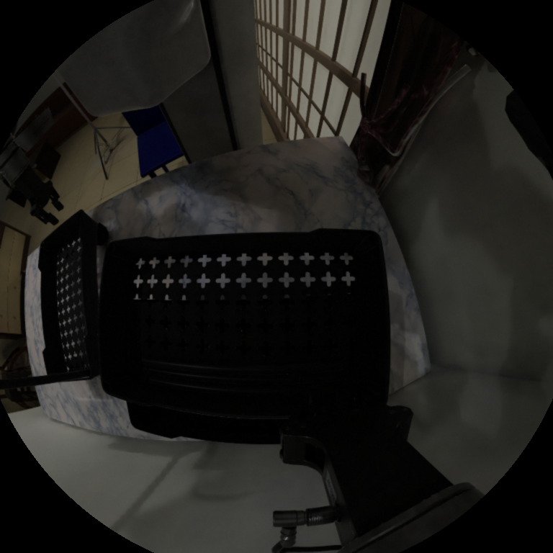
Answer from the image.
In the tool frame, the black rod at pixel <209, 367> is offset from the fingertips by 13 centimeters left, 1 centimeter up and 6 centimeters forward.
The distance from the fingertips to the point at <425, 392> is 29 centimeters.
Only counting the approach direction, the point at <281, 290> is forward of the fingertip plane by 7 centimeters.
The gripper's remaining advance to be level with the point at <436, 302> is 18 centimeters.
Seen from the wrist camera, the point at <281, 290> is offset from the fingertips by 4 centimeters left.
The end effector points straight at the point at <436, 302> after shifting 30 centimeters right and 8 centimeters up.
